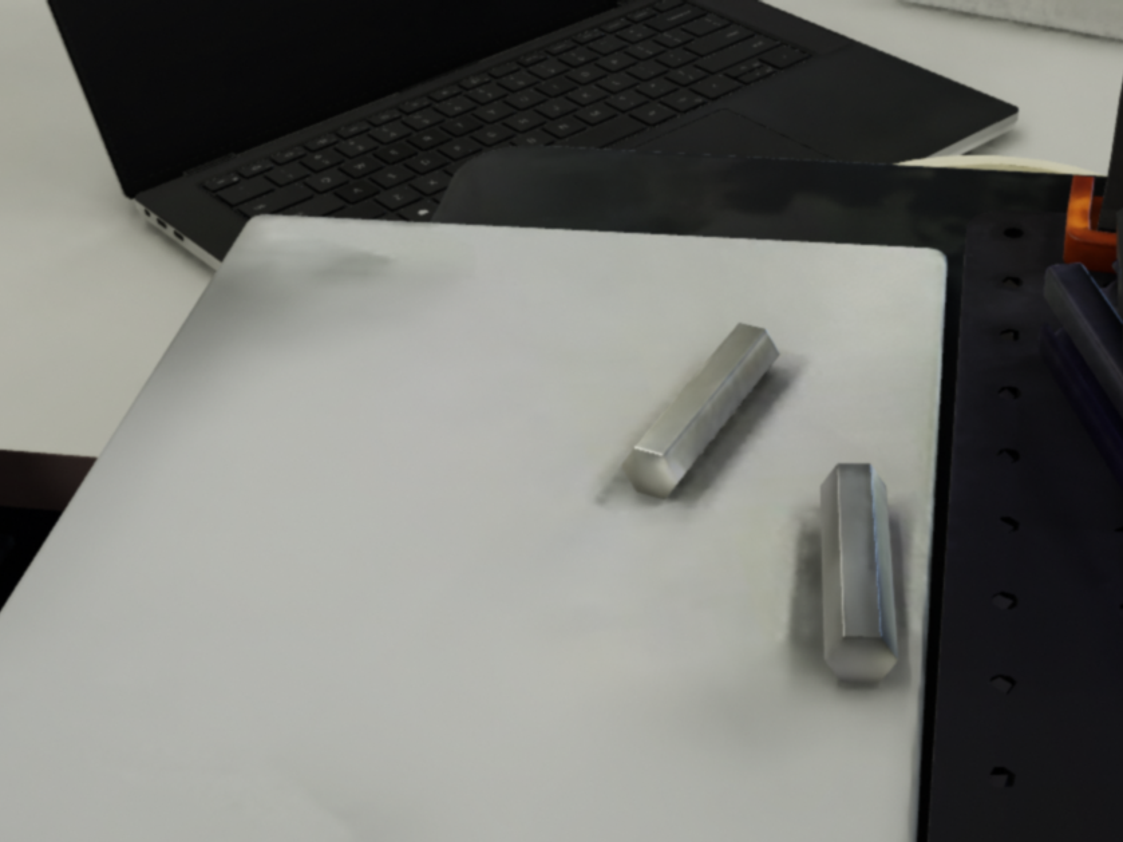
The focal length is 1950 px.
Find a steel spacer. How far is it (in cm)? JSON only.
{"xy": [859, 616], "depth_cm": 39.0}
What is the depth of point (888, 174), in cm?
57.8
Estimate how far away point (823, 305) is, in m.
0.506
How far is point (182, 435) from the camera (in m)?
0.474
